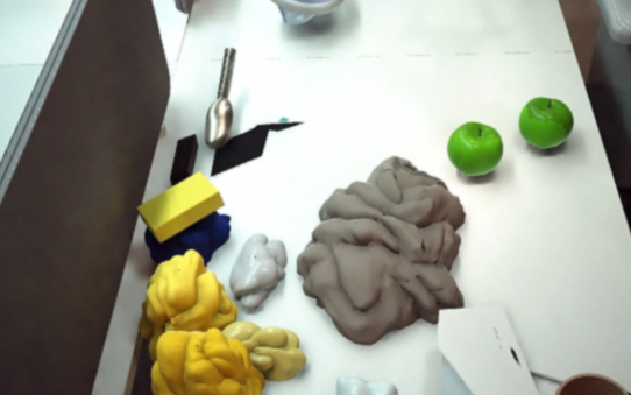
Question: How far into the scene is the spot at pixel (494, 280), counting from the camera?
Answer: 108.3 centimetres

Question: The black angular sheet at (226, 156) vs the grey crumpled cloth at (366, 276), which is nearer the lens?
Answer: The grey crumpled cloth

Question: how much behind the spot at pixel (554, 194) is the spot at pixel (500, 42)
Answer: 27.1 centimetres

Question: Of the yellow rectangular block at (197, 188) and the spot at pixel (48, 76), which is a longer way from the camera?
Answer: The yellow rectangular block at (197, 188)

